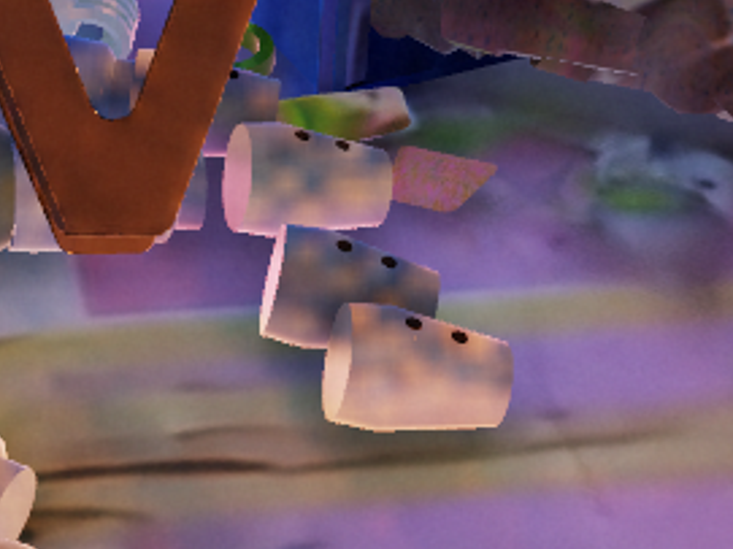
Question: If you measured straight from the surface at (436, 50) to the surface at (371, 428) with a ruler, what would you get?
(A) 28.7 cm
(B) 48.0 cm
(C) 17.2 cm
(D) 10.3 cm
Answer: (C) 17.2 cm

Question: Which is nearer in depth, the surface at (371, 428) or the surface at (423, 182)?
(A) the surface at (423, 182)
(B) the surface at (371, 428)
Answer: (B) the surface at (371, 428)

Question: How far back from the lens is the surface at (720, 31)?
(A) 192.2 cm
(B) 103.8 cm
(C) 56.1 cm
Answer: (C) 56.1 cm

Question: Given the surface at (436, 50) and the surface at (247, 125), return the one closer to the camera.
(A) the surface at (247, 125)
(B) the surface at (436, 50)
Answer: (A) the surface at (247, 125)

